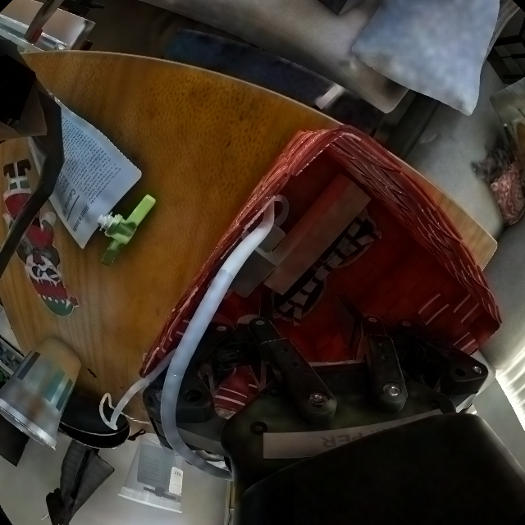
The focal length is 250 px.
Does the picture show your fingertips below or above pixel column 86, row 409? Above
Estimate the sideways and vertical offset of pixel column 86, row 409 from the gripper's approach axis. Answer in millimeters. Left 281 millimeters; down 200 millimeters
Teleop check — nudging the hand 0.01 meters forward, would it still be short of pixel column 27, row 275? Yes
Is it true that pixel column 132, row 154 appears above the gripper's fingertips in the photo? Yes
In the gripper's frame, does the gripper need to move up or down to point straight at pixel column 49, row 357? Down
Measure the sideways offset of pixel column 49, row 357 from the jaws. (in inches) Left 10.8 inches
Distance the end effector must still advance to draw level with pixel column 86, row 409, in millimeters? Approximately 36 millimeters
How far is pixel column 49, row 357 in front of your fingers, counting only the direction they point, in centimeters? Approximately 1.3 centimeters
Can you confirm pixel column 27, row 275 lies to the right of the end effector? No
